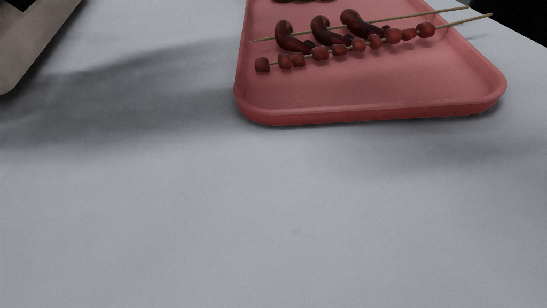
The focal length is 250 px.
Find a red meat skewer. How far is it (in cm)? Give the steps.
Pixel: (403, 35)
Opposite edges: (254, 67), (491, 15)
Apparent span = √((491 − 254)² + (67 − 15)²) = 243 px
Real span ≈ 24.1 cm
Distance from the camera = focal length × real span ÷ apparent span = 250 × 24.1 ÷ 243 = 24.8 cm
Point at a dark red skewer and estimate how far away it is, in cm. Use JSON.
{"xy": [356, 25], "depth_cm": 25.5}
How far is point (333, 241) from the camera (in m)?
0.136
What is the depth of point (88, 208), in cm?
16.0
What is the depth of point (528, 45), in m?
0.246
